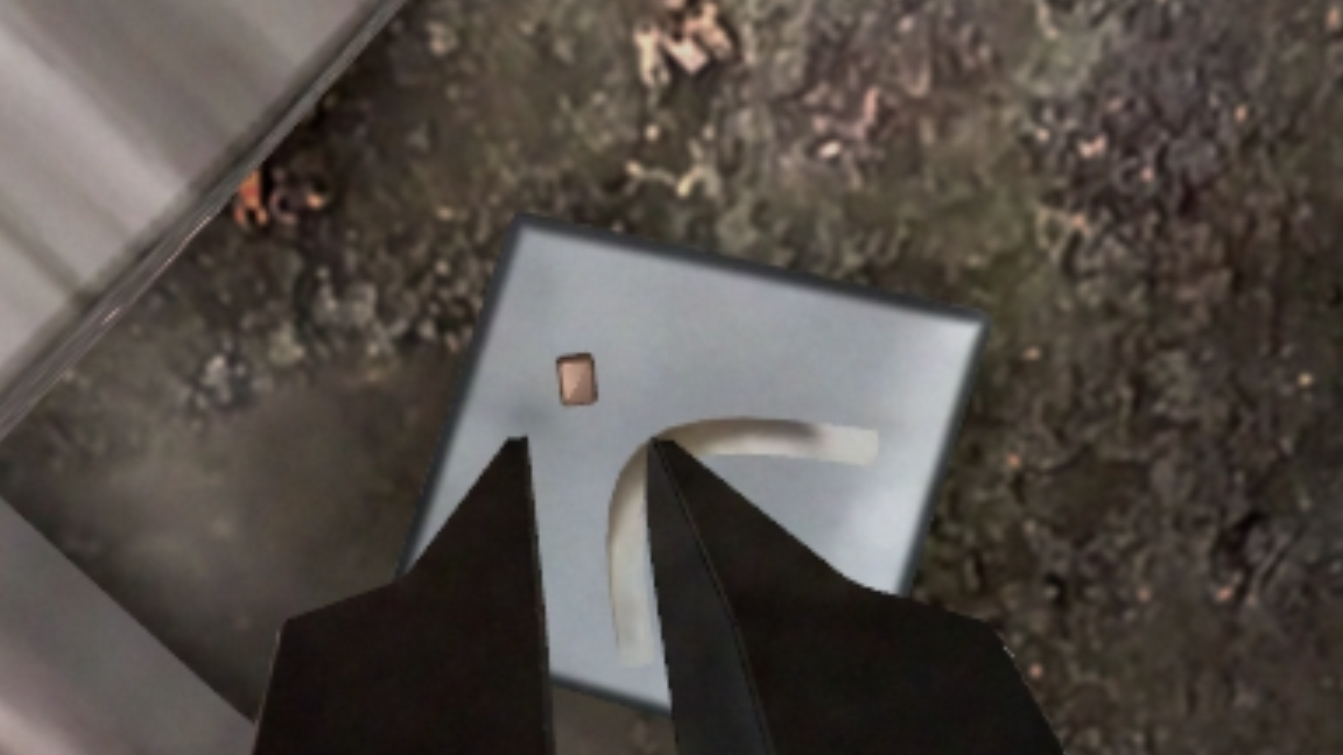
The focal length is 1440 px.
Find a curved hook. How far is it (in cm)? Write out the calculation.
Position in the image: (634, 623)
Edges: (627, 461), (630, 667)
Apparent size = √((630 - 627)² + (667 - 461)²) = 206 px
Real size ≈ 1.7 cm
Distance from the camera = focal length · real size / apparent size = 1440 · 1.7 / 206 = 11.9 cm
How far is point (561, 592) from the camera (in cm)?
12.0
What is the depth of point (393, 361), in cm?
11.9
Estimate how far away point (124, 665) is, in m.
0.116
